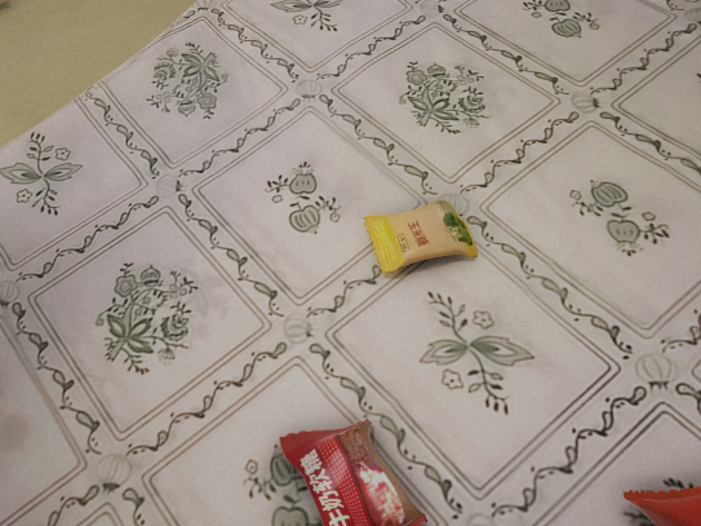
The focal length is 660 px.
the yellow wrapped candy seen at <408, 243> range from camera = 10.8 inches
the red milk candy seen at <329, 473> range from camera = 8.7 inches
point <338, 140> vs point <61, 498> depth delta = 3.1 inches
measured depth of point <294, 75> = 13.3 inches
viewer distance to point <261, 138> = 12.7 inches
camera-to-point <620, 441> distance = 9.3 inches
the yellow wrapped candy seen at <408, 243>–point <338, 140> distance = 2.8 inches
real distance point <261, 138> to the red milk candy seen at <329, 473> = 6.7 inches
